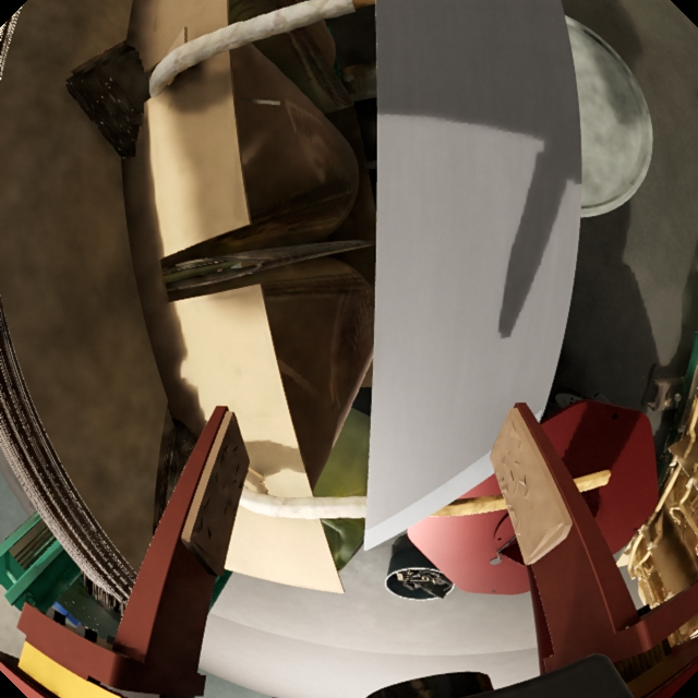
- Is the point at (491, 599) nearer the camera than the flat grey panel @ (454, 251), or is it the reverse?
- the flat grey panel @ (454, 251)
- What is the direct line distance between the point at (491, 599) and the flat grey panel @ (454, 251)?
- about 1544 millimetres
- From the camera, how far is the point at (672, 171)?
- about 426 millimetres
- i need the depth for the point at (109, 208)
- about 137 millimetres
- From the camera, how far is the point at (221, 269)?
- about 576 millimetres
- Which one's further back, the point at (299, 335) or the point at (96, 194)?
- the point at (299, 335)
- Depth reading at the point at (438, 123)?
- about 82 millimetres
